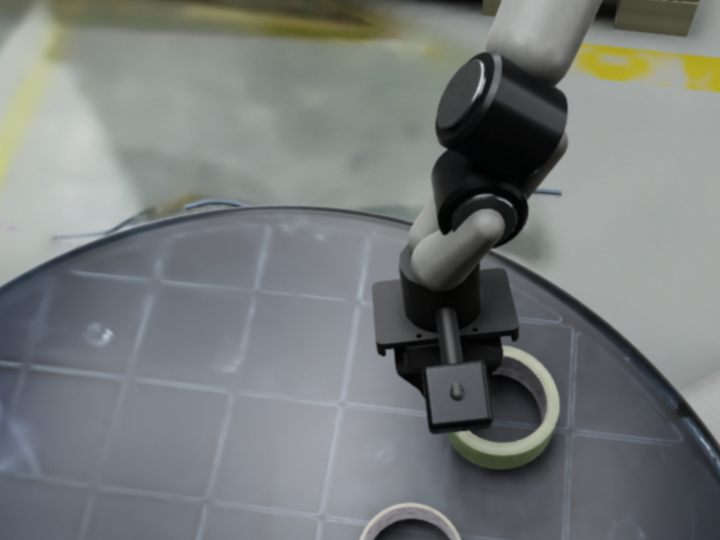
**Estimate depth: the yellow green tape roll at pixel (469, 445).
(A) 28.7 inches (B) 57.1 inches**
(A) 28.7 inches

**Estimate depth: the spot at (301, 509).
(A) 16.1 inches (B) 30.1 inches (C) 56.5 inches (D) 106.0 inches**
(B) 30.1 inches

**Estimate depth: the spot at (478, 113).
(A) 19.7 inches (B) 13.5 inches**
(A) 19.7 inches

